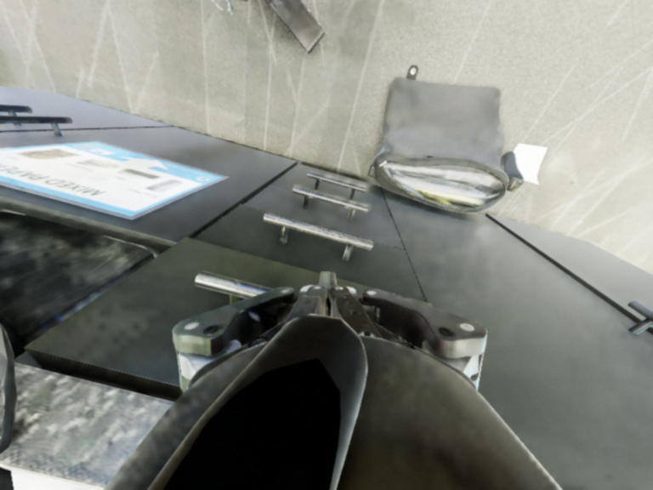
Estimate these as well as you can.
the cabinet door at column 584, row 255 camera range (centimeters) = 60
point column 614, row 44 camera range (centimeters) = 58
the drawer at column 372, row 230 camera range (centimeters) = 41
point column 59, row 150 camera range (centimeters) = 37
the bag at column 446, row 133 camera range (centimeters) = 68
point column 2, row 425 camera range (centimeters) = 10
